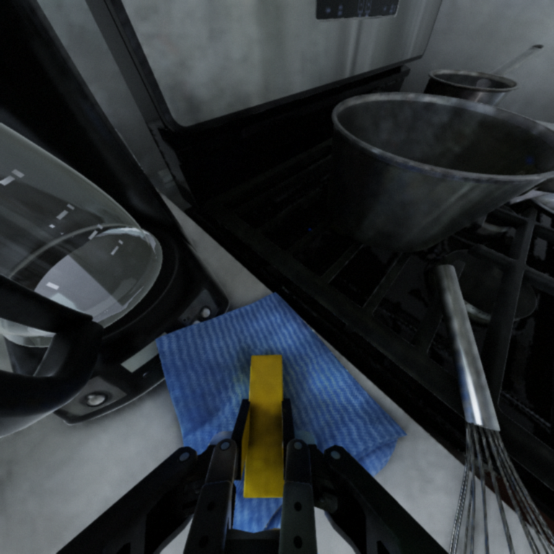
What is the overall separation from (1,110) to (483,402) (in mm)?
405

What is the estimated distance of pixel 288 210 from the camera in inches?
9.44

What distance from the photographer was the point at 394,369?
173 mm

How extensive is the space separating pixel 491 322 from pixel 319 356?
6.86 inches

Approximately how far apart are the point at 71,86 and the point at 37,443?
0.267 metres

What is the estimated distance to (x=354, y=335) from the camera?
0.191 m

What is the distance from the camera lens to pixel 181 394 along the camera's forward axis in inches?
5.40

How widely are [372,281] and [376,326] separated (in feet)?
0.406

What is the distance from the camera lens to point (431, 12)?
406mm

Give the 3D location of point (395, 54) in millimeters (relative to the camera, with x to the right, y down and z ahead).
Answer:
(267, -501, 388)

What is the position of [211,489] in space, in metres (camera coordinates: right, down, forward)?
(-0.026, 0.084, 0.068)

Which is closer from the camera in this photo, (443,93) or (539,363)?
(539,363)

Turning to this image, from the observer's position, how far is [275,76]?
0.766 feet

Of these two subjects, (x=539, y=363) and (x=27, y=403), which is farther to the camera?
(x=539, y=363)

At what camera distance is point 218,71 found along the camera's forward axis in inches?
7.47

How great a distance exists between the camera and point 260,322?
185 mm

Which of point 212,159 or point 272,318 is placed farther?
point 212,159

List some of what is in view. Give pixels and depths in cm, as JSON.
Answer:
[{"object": "grate", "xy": [334, 301], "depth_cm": 16.9}, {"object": "smaller pot", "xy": [458, 83], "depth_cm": 38.6}, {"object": "larger pot", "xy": [461, 160], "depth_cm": 21.3}, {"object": "silver whisk", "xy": [446, 280], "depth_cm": 15.7}]
